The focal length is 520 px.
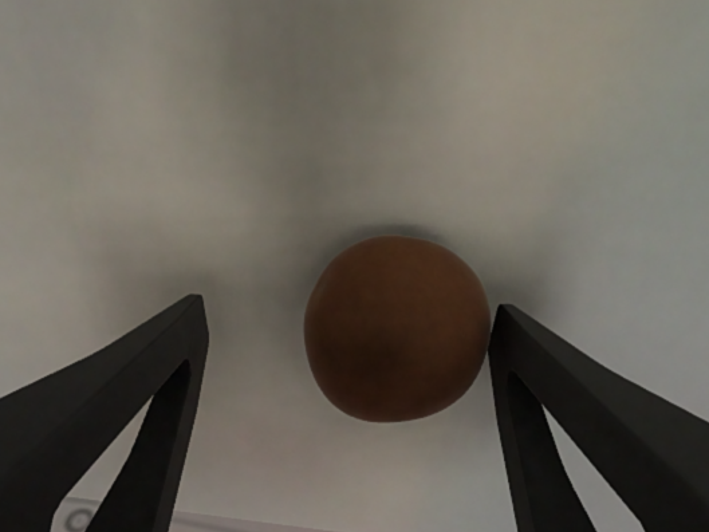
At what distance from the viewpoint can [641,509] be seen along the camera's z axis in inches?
2.47

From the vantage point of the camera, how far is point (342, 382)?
103 millimetres

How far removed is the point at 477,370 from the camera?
10.9 cm

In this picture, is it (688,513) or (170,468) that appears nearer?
(688,513)

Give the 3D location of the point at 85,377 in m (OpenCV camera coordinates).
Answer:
(-0.038, 0.017, 0.073)

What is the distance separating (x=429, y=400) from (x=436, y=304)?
2.0cm

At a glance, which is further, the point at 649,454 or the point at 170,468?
the point at 170,468

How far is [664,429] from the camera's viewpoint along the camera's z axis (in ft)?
0.216

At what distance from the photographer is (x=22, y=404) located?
65mm

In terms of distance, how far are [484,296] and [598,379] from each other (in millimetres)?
33

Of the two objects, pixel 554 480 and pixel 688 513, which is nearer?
pixel 688 513

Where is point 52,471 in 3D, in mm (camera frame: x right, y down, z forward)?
(-35, 25, 59)

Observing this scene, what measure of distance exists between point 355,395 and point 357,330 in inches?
0.56

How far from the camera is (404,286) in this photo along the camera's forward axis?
0.329ft

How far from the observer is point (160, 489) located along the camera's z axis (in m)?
0.094

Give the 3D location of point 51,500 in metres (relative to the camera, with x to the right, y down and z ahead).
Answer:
(-0.036, 0.028, 0.059)

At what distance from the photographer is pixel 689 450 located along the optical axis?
6.1 centimetres

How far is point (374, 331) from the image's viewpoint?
9.8 cm

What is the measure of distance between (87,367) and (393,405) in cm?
5.7

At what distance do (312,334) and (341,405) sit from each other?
0.016 metres
